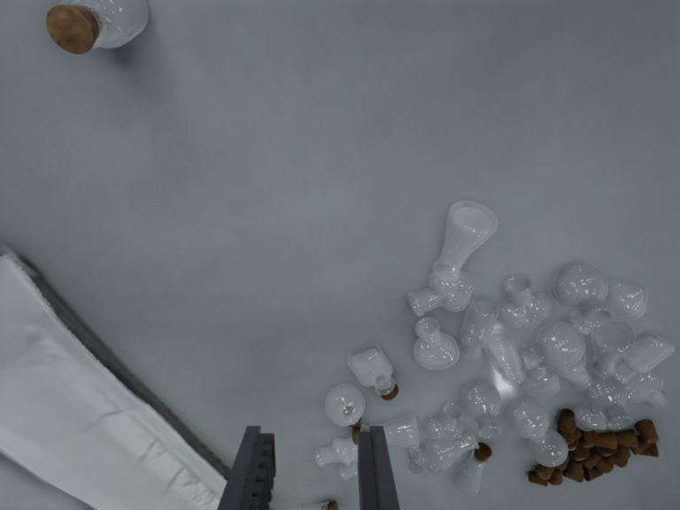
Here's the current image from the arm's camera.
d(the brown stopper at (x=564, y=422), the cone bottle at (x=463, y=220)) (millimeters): 147
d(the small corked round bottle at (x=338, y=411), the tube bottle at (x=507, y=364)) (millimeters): 75
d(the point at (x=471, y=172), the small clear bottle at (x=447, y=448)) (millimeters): 156
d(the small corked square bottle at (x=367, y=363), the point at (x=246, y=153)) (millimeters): 101
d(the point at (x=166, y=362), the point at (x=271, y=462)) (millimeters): 111
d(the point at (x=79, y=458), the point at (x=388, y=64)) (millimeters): 224
